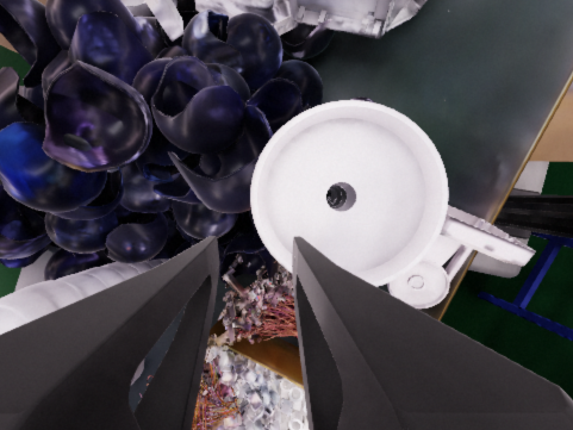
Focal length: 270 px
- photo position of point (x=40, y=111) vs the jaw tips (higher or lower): higher
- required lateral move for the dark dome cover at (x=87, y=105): left
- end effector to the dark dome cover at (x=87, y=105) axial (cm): 24.2
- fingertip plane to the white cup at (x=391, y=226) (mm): 39
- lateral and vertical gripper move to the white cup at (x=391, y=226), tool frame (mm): 70 to the right, 14 down
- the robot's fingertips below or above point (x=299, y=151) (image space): below
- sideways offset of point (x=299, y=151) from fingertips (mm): 22 to the right
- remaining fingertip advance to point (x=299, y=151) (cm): 6.4
